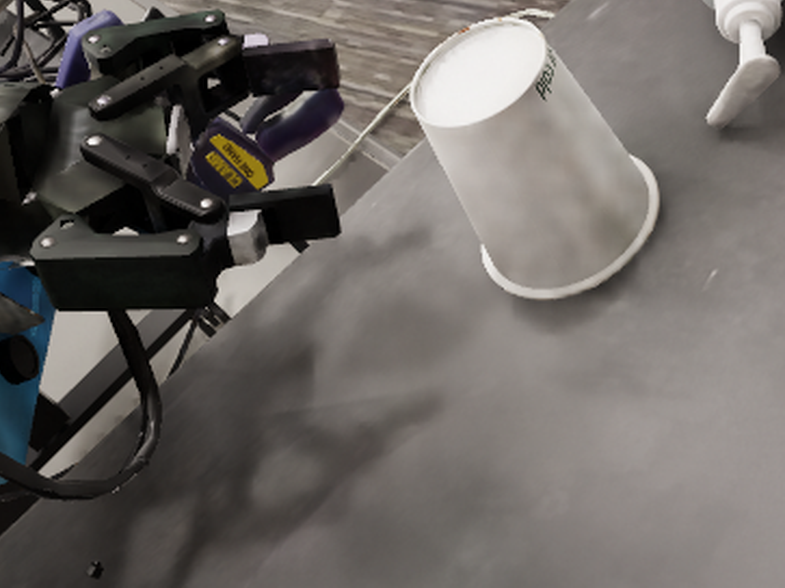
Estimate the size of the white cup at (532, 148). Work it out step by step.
Real size ≈ 11.3 cm
Edges: (471, 25), (600, 283)
Size in the image = sqrt((600 - 471)^2 + (283 - 25)^2) = 288 px
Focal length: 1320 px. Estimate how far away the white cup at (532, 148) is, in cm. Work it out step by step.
Distance = focal length * real size / size in the image = 1320 * 11.3 / 288 = 51.8 cm
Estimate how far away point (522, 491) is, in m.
0.484
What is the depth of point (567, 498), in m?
0.474
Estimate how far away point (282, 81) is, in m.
0.548
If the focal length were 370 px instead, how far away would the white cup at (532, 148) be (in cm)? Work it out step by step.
Distance = focal length * real size / size in the image = 370 * 11.3 / 288 = 14.5 cm
